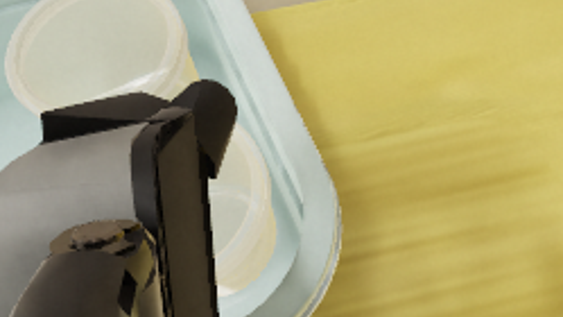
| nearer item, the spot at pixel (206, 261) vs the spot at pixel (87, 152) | The spot at pixel (87, 152). |
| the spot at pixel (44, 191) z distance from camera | 7.2 centimeters. |
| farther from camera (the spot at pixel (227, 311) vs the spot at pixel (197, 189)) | The spot at pixel (227, 311). |
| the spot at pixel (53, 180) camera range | 7.3 centimeters. |
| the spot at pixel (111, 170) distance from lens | 7.4 centimeters. |
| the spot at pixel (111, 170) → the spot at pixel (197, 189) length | 2.1 centimeters. |
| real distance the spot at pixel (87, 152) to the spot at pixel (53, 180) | 0.5 centimeters. |
